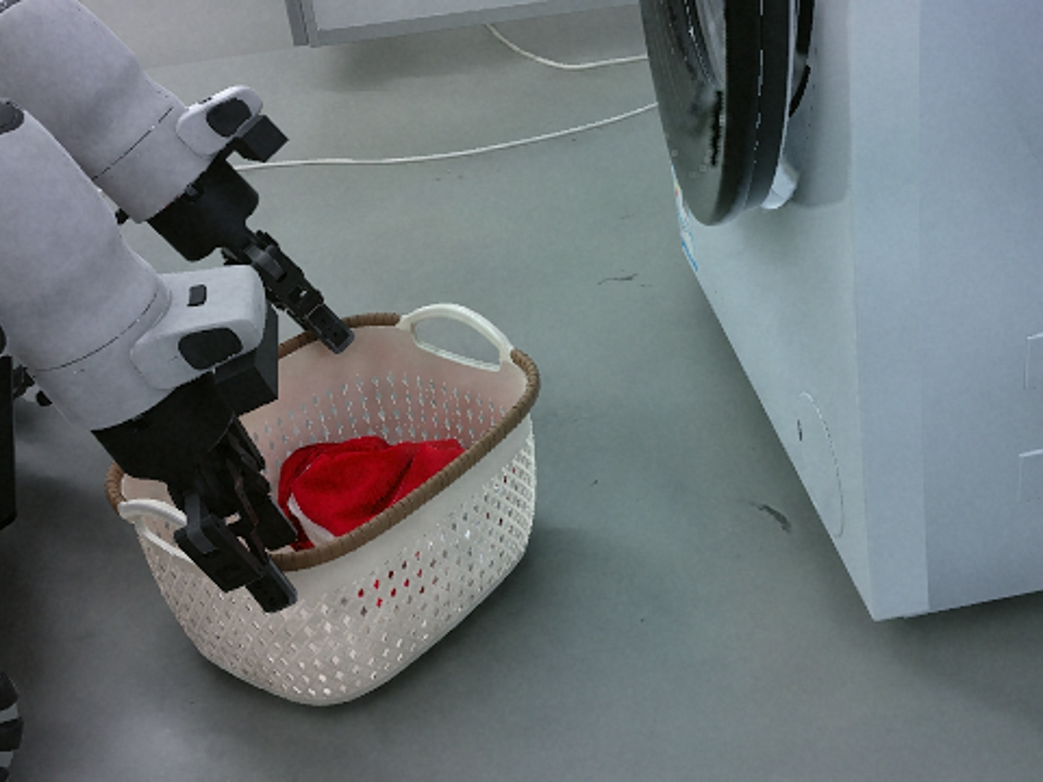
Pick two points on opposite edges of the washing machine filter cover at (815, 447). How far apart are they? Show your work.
Actual size: about 11.0 cm
Edges: (801, 391), (838, 538)
Apparent size = sqrt((838 - 801)^2 + (538 - 391)^2) = 152 px
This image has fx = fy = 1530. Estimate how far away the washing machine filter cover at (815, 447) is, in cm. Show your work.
Depth = focal length * actual size / apparent size = 1530 * 11.0 / 152 = 110.7 cm
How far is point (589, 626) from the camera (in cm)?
112.5
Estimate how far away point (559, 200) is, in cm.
175.1
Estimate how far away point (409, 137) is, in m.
1.946
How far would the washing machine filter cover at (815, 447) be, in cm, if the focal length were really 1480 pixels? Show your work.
Depth = focal length * actual size / apparent size = 1480 * 11.0 / 152 = 107.1 cm
